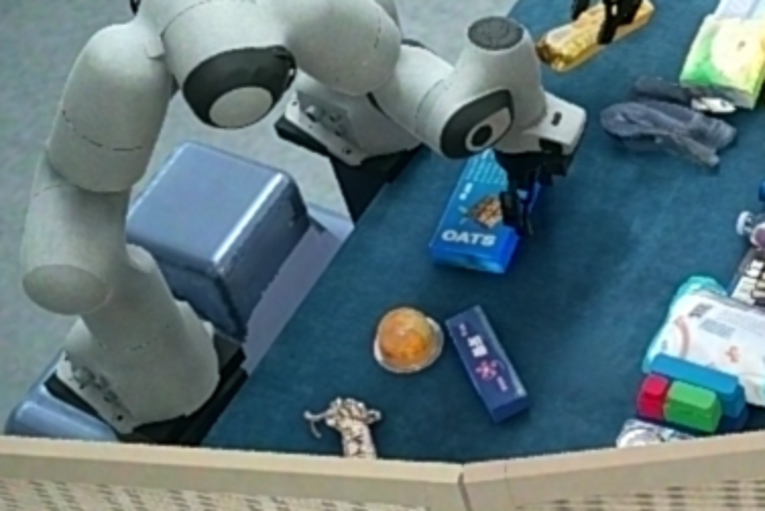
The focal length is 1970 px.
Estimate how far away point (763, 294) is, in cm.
251.7
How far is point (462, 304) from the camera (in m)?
2.595
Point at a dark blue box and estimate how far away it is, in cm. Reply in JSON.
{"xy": [487, 359], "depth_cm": 250.3}
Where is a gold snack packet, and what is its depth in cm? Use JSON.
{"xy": [584, 33], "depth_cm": 270.0}
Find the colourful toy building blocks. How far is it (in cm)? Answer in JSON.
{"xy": [700, 387], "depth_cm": 237.6}
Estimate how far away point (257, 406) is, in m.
2.540
